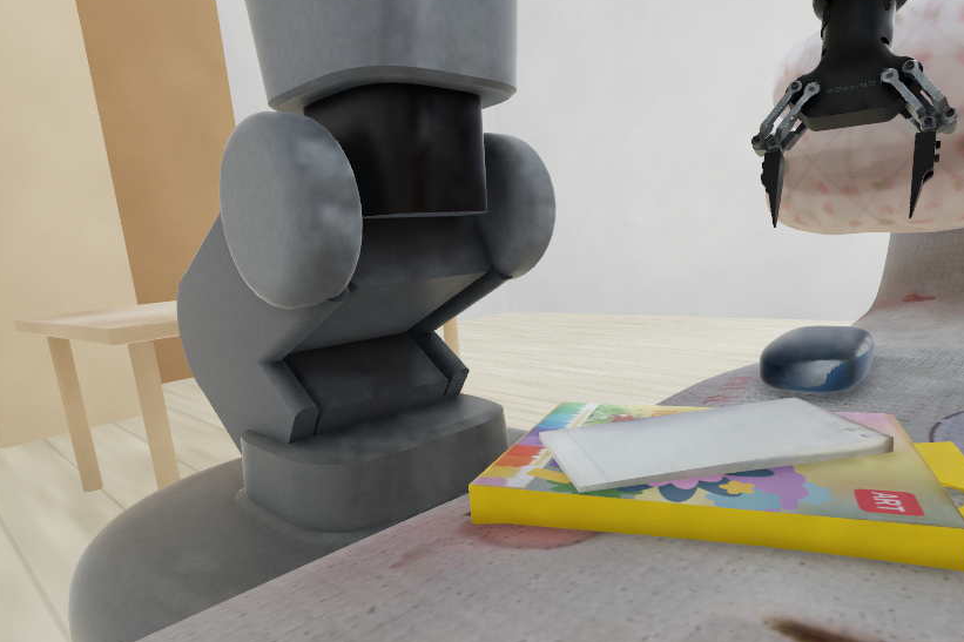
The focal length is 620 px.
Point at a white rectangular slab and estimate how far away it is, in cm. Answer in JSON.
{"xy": [808, 441], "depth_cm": 25.6}
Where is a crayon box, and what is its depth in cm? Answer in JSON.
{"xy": [837, 502], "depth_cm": 21.3}
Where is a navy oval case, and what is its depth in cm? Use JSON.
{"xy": [853, 356], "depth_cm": 39.3}
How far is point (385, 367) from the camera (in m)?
0.65
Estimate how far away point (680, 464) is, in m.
0.25
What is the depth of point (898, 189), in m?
0.70
